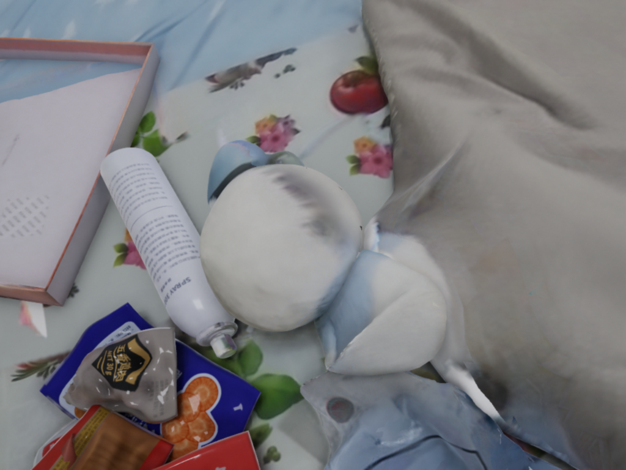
How far is pixel (222, 218) from where the picture was taken, in cm? No need to be exact. Answer in a sentence. Seen from the camera, pixel (222, 218) lies at a depth of 36 cm.
Given 90 cm, is the grey snack packet at (150, 364) nearer the camera than that? Yes.
dist pixel (222, 218) to the white spray can at (181, 269), in cm? No need to be exact. Answer in a sentence. distance from pixel (222, 218) to the white spray can at (181, 269) is roughly 7 cm
From the camera's point of view, is the white spray can at (181, 269) more than 50 cm away? No.
What is the direct line distance between pixel (364, 51) and the grey snack packet at (150, 364), in cm? No need to be exact. Answer in a sentence. Between pixel (364, 51) and the grey snack packet at (150, 364), the distance is 39 cm.
does pixel (68, 153) sit closer to the lens than pixel (279, 214) does No.
How far off is pixel (612, 249) from whoever took this picture, in cm? No need to be exact. Tell me briefly. The depth at pixel (612, 249) is 31 cm.
